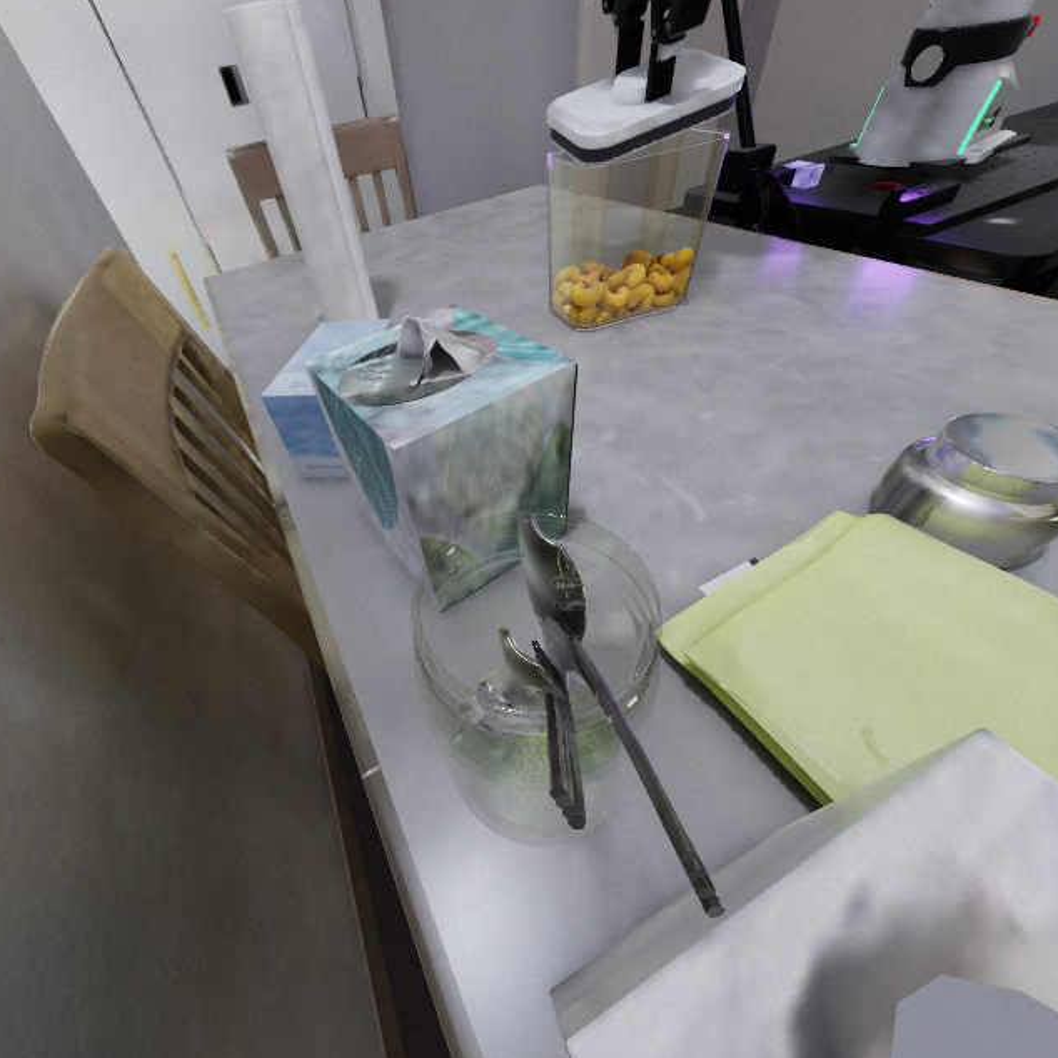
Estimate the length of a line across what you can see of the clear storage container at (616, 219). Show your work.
Physical span: about 16.0 cm
Opposite edges: (547, 231), (704, 227)
Span in the image = sqrt((704 - 547)^2 + (231 - 227)^2) = 157 px
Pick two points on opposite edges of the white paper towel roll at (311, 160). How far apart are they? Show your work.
Physical span: about 6.2 cm
Opposite edges: (277, 172), (336, 152)
Span in the image = sqrt((336 - 277)^2 + (172 - 152)^2) = 62 px
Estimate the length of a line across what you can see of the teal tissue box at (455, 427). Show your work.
Physical span: about 15.2 cm
Opposite edges: (348, 475), (577, 374)
Span in the image = sqrt((577 - 348)^2 + (475 - 374)^2) = 250 px
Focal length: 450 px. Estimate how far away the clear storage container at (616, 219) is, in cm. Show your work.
Distance from the camera = focal length * physical span / span in the image = 450 * 16.0 / 157 = 45.9 cm
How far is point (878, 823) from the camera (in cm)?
8.8
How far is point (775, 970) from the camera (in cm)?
7.7
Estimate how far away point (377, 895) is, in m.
0.811
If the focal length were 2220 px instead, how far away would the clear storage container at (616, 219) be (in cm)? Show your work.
Distance from the camera = focal length * physical span / span in the image = 2220 * 16.0 / 157 = 226.2 cm
